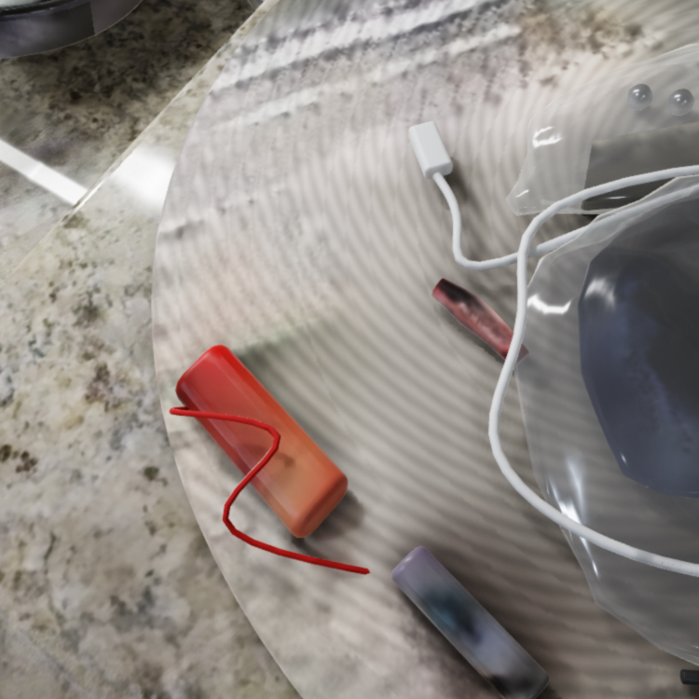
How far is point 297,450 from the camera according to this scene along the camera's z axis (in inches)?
9.70

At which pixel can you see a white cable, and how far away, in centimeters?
[423, 143], 29.4 centimeters

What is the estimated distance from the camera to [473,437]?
25.6 centimetres

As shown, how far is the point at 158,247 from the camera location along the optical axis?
1.004 ft

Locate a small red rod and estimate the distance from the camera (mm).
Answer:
[462,309], 266 mm

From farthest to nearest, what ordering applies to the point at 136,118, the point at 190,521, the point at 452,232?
the point at 136,118, the point at 452,232, the point at 190,521

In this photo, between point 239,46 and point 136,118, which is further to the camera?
point 136,118

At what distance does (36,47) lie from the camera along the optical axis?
45.9cm

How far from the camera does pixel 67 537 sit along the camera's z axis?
10.45 inches

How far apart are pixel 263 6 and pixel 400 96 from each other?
93mm

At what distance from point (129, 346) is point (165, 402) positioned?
33mm

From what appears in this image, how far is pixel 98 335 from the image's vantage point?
0.980ft

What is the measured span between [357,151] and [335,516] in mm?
148

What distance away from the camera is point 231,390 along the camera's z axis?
258mm

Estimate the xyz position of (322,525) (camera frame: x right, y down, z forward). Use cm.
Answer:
(-0.9, 5.7, 25.1)

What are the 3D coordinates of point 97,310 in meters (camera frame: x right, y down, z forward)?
(-0.098, -0.015, 0.304)

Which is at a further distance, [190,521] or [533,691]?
[190,521]

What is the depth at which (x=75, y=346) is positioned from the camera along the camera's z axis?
0.298m

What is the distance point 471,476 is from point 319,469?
5.0 centimetres
